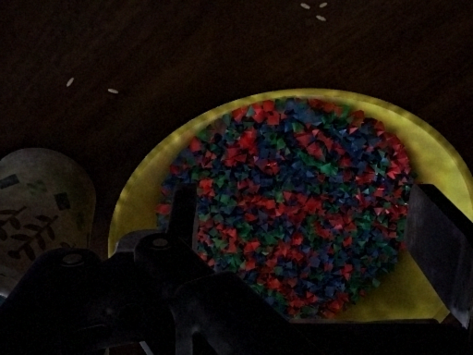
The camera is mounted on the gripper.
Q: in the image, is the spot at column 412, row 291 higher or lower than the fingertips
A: Lower
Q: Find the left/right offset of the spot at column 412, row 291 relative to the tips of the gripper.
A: Right by 79mm
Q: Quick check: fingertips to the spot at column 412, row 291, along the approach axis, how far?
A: 85mm
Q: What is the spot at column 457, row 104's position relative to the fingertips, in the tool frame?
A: Right by 106mm, up by 0mm and forward by 123mm
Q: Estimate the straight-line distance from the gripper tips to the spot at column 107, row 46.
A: 149mm
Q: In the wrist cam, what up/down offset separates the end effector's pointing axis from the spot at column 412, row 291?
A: Down by 94mm
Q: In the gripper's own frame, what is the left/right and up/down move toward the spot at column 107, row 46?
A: Left by 81mm and up by 33mm
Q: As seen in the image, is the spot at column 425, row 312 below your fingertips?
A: Yes
